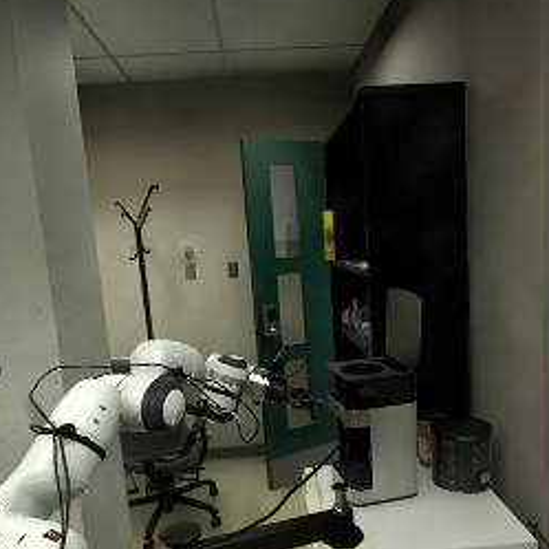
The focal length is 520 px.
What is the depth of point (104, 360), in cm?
185.0
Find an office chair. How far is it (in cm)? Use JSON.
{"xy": [170, 457], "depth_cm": 267.6}
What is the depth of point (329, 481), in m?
1.560
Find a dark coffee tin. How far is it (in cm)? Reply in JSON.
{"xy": [448, 472], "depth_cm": 145.0}
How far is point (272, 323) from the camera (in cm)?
309.3
